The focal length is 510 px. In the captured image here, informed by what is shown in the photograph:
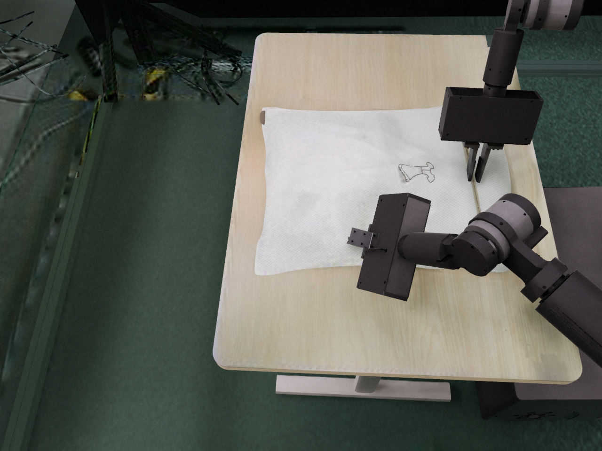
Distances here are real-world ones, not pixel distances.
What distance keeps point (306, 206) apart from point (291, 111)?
10.07 inches

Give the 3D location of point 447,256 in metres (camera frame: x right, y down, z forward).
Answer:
(0.191, 0.041, 0.660)

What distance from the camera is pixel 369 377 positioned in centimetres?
120.7

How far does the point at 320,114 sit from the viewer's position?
42.01 inches

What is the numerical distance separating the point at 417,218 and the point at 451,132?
22.9 cm

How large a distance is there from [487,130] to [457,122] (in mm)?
56

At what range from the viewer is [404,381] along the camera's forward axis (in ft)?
4.533

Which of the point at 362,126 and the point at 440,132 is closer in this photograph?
the point at 440,132

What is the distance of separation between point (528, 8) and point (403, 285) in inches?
18.29

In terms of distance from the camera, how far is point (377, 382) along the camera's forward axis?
1.259 meters

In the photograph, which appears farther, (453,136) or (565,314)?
(453,136)

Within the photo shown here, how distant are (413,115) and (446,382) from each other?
29.41 inches

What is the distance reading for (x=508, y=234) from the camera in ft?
1.967

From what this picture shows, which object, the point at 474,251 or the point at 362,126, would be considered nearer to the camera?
the point at 474,251

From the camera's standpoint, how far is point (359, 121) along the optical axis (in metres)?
1.040

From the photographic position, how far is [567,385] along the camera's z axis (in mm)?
1091

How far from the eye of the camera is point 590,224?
50.49 inches

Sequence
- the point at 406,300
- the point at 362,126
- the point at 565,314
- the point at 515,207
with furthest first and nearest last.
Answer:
the point at 362,126 > the point at 406,300 > the point at 515,207 > the point at 565,314

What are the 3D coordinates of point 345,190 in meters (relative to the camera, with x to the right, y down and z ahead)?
(0.083, -0.065, 0.945)

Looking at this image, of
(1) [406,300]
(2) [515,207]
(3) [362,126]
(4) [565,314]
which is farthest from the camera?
(3) [362,126]

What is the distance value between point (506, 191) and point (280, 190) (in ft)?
1.406

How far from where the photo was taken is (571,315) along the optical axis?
55.9 cm

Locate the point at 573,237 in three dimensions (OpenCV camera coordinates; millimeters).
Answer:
(679, 31, 1265)
